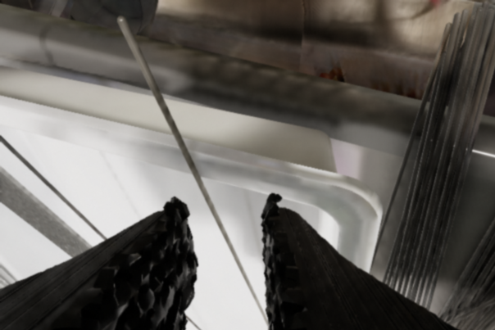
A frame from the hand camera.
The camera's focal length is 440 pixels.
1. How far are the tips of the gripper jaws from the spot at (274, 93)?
~120 millimetres.
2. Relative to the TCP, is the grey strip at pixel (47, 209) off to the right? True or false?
False.
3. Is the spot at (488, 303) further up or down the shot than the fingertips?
Down.
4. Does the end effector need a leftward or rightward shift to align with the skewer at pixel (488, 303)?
Right.
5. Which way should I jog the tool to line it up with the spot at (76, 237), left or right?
Left.
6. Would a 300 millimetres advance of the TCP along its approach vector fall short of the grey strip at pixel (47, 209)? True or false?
False.
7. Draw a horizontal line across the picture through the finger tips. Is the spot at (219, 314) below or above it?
Below.
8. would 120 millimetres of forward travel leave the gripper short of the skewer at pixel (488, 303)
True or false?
False.
